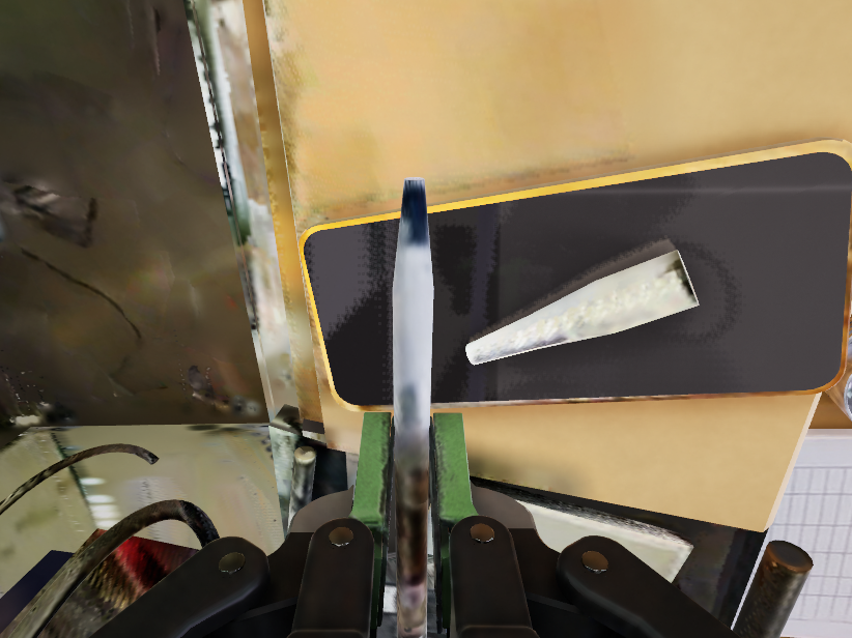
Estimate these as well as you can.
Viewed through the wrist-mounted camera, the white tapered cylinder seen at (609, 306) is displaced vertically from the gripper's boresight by 27 millimeters up.
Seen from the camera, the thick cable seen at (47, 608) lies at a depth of 287 millimeters.
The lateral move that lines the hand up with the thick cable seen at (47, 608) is 193 millimeters to the left.
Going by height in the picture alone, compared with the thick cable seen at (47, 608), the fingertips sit higher.
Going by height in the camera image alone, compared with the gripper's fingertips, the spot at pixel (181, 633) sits lower.
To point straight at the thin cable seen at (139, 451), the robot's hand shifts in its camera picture down.
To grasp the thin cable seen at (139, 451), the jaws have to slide left.
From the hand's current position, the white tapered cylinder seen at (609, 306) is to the right.
